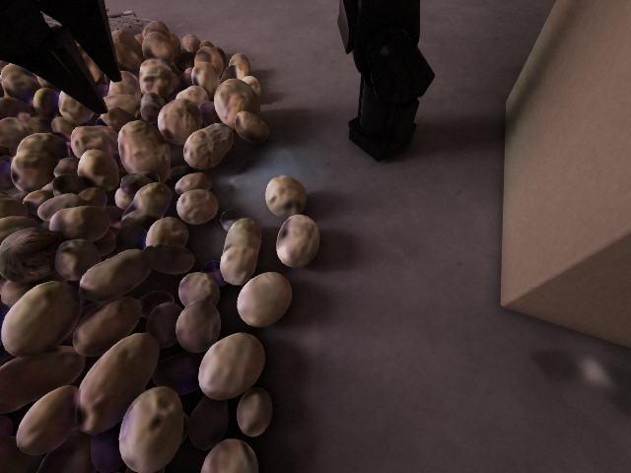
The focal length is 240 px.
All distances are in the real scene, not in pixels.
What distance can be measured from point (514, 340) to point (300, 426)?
0.190m

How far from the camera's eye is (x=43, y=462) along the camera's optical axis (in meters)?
0.161

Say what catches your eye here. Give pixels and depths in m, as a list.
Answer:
- wire shelf (123,15): 0.557 m

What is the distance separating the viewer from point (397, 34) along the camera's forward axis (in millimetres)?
196

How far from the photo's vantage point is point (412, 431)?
177mm

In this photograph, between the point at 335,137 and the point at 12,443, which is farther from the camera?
the point at 335,137

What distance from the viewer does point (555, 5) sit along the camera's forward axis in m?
0.260

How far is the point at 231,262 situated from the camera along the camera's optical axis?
221 millimetres

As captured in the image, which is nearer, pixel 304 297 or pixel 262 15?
pixel 304 297

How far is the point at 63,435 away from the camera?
0.481ft

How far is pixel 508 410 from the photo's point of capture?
0.179 m

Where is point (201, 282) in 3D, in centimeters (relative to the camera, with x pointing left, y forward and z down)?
(10.5, 21.9, 4.2)

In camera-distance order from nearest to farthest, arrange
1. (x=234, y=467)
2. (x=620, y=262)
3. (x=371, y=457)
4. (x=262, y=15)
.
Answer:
(x=620, y=262), (x=234, y=467), (x=371, y=457), (x=262, y=15)

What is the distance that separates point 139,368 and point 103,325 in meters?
0.046

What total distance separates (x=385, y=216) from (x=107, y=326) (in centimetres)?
26.9

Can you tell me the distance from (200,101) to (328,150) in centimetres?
21.7

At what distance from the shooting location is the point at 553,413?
17.7 centimetres

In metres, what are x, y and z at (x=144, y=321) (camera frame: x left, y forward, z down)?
(0.166, 0.232, 0.083)
